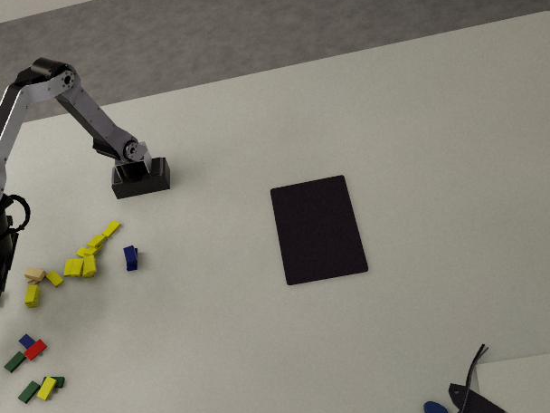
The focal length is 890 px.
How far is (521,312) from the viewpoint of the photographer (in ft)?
5.145

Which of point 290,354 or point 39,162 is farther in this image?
point 39,162

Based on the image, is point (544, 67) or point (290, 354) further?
point (544, 67)

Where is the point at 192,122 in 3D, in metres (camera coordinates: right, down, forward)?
(-0.194, -0.196, 2.068)

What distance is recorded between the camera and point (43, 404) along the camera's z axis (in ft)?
5.329

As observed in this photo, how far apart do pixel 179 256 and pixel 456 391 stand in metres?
0.618

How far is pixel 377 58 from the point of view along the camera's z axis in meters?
2.088

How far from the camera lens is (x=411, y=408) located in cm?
148.6

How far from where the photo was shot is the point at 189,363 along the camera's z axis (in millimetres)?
1625

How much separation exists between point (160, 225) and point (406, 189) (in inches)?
20.27

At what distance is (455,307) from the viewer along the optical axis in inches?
62.99

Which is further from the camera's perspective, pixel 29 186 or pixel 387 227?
pixel 29 186

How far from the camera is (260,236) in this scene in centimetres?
179.5

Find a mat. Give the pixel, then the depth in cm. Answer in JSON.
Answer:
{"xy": [314, 246], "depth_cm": 174.8}

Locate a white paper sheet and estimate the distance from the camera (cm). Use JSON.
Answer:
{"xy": [523, 394], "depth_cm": 146.4}

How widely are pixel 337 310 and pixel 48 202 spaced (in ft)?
2.445

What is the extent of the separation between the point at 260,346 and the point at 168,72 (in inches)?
78.38

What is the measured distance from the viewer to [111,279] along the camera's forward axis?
1.796 meters

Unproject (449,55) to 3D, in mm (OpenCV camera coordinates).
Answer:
(391, -340, 2045)
